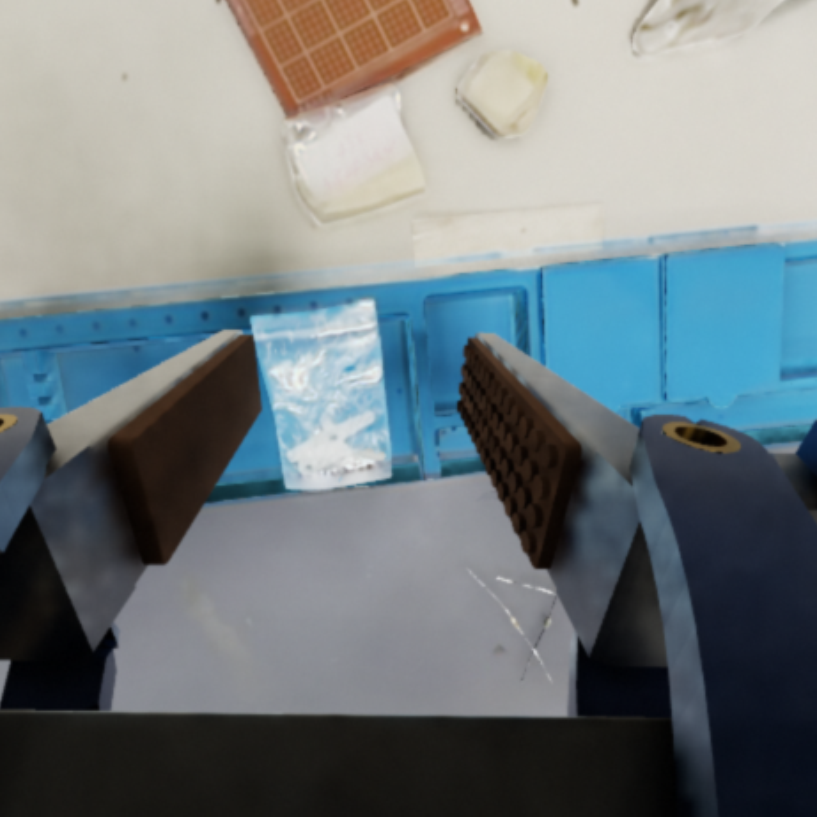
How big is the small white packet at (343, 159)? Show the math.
True size ~ 4.1 cm
Edges: (292, 176), (408, 138)
Apparent size = sqrt((408 - 292)**2 + (176 - 138)**2) = 122 px
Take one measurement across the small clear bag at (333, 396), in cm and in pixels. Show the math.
True size ~ 4.0 cm
Edges: (271, 405), (384, 389)
Apparent size = sqrt((384 - 271)**2 + (405 - 389)**2) = 114 px
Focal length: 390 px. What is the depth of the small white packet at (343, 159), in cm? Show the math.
Distance = focal length * true size / apparent size = 390 * 4.1 / 122 = 13.1 cm
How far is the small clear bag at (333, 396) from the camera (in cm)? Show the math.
Distance = focal length * true size / apparent size = 390 * 4.0 / 114 = 13.7 cm
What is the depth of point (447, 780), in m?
0.018
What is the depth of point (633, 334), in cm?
13.3
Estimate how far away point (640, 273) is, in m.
0.131
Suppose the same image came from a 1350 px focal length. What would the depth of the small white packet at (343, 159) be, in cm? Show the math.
Distance = focal length * true size / apparent size = 1350 * 4.1 / 122 = 45.4 cm
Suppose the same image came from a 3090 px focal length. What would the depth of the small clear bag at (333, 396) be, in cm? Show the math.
Distance = focal length * true size / apparent size = 3090 * 4.0 / 114 = 108.4 cm
